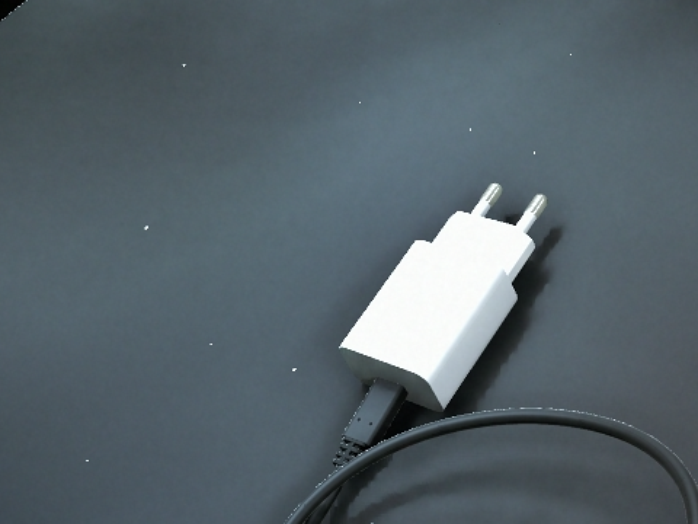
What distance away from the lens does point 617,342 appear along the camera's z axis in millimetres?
447

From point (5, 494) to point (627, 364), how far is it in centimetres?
22.7

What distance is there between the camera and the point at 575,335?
1.493ft

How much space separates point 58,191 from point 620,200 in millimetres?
253

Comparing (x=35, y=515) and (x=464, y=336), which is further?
(x=35, y=515)

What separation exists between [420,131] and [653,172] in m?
0.099

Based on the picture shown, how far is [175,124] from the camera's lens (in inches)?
24.03

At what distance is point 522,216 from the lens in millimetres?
479

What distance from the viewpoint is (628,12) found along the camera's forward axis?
546mm

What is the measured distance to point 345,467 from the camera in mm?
433

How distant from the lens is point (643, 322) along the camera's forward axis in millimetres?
448

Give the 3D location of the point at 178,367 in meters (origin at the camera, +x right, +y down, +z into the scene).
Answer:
(-0.063, 0.039, 0.513)

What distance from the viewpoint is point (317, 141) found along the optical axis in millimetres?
566

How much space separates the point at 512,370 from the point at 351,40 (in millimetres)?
203

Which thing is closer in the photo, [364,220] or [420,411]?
[420,411]

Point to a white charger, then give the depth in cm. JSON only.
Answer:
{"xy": [470, 284], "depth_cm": 45.5}

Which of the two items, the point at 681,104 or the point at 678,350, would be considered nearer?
the point at 678,350

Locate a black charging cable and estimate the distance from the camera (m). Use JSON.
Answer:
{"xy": [364, 453], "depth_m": 0.433}

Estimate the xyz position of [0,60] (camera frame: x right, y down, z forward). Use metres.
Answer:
(-0.174, -0.101, 0.700)
